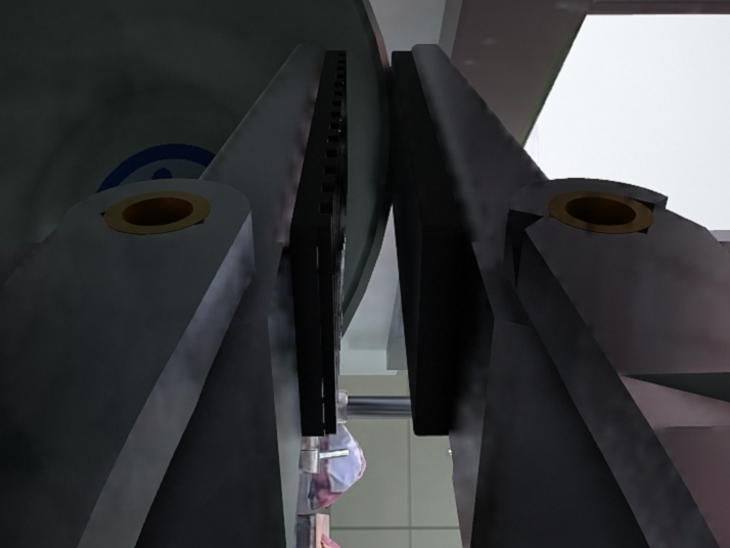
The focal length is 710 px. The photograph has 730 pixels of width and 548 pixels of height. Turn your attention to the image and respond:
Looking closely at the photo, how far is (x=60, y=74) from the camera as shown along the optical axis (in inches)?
6.01

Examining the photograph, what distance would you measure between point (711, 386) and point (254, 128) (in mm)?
52

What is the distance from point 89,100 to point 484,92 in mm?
348

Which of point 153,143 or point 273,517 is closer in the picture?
point 273,517

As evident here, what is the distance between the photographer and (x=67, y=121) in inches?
6.20

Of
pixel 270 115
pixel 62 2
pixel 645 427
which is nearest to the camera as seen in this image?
pixel 645 427

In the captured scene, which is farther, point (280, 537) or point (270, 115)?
point (270, 115)

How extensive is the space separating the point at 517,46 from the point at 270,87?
14.35 inches

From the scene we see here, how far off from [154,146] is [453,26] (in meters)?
0.298

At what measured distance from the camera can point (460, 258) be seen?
0.172ft

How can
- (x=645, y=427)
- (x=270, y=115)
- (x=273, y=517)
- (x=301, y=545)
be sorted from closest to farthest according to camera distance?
1. (x=645, y=427)
2. (x=273, y=517)
3. (x=270, y=115)
4. (x=301, y=545)

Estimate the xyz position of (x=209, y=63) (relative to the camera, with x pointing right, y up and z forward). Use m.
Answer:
(-0.033, 0.044, 0.150)

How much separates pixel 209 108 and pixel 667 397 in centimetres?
14.2

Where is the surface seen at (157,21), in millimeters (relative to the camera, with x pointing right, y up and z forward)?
(-43, 52, 147)

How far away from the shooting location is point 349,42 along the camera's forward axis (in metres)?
0.112

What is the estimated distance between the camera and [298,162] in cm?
6.3

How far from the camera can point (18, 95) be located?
0.151 meters

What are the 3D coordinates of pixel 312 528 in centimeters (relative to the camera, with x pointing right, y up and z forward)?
(-7.9, -38.3, 106.4)

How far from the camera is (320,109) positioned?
7.8cm

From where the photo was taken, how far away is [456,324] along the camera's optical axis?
0.055 meters

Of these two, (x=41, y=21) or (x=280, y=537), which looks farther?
(x=41, y=21)

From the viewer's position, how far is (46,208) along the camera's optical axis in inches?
6.21

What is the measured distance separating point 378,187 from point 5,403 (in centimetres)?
7.6
